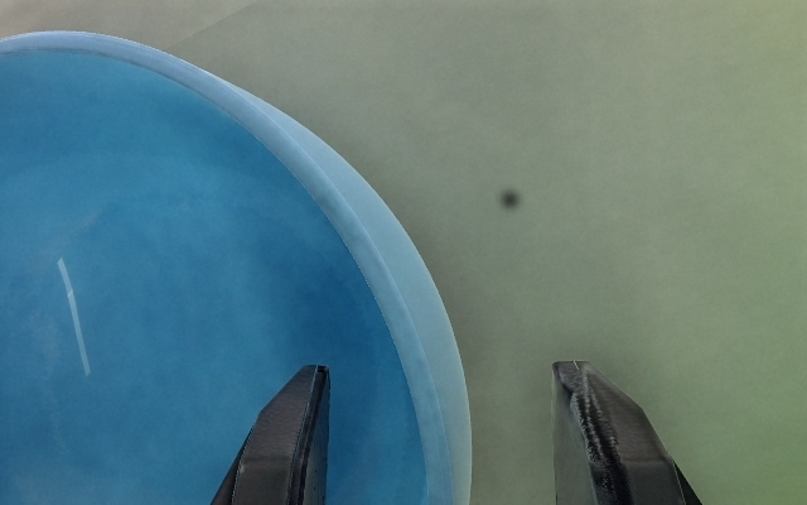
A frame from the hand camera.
Compare pixel 518,359 and pixel 9,378: which is nearer the fingertips?
closer: pixel 518,359
what sideways move puts the gripper in line with pixel 189,20? Roughly is fine.
Probably 2 in to the left.
depth from camera for pixel 189,20
Roughly is fine.
I'd say 7 in.
